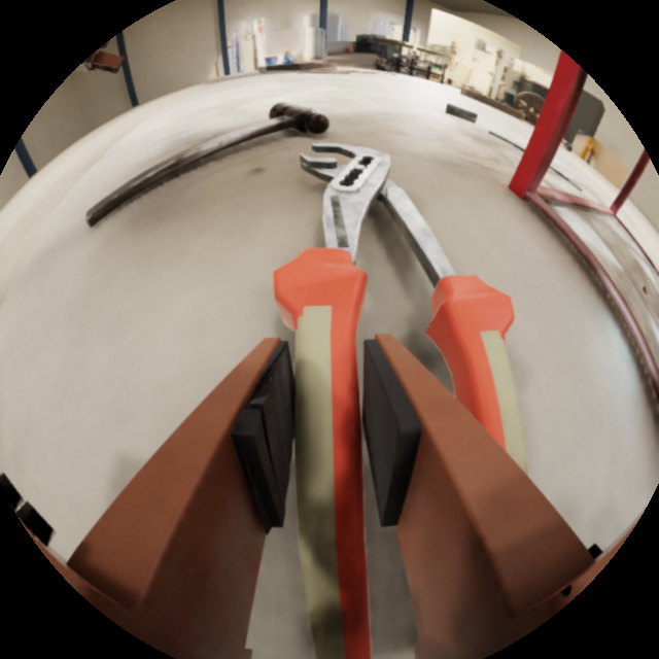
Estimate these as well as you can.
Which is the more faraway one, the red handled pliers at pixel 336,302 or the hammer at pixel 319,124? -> The hammer
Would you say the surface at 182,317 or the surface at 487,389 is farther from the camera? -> The surface at 182,317
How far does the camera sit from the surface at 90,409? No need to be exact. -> 8cm
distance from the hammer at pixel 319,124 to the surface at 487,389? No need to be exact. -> 28cm
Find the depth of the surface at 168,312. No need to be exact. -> 11cm
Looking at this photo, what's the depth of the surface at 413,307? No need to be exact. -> 11cm
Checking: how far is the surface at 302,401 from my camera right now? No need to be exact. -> 6cm
